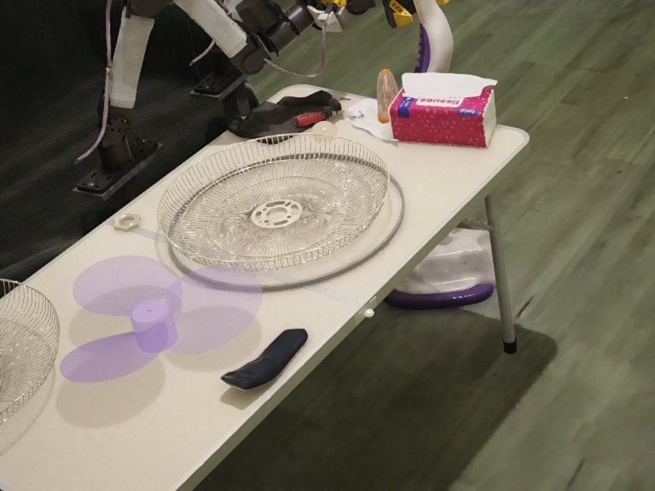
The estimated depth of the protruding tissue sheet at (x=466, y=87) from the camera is 2.41 meters.
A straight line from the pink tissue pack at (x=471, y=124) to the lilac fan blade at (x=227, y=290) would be 0.64 meters long.
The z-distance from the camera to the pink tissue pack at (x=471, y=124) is 2.37 meters.
